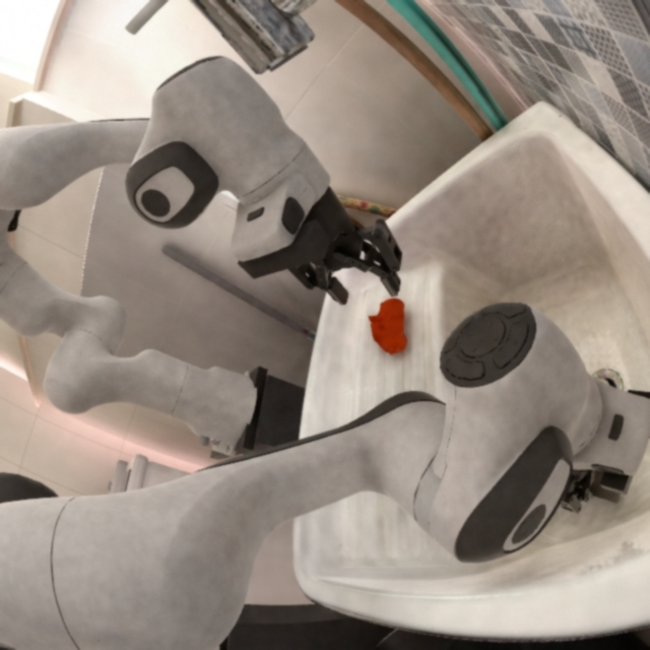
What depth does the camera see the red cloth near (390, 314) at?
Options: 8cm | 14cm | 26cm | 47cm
47cm

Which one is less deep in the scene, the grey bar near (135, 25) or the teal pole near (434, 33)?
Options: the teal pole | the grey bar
the grey bar

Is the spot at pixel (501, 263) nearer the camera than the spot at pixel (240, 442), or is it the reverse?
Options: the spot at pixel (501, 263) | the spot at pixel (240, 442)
the spot at pixel (501, 263)

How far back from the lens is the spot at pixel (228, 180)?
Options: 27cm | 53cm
27cm

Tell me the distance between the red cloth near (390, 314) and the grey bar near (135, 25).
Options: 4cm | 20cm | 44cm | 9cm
44cm

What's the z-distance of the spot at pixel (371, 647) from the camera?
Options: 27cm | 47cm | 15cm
47cm

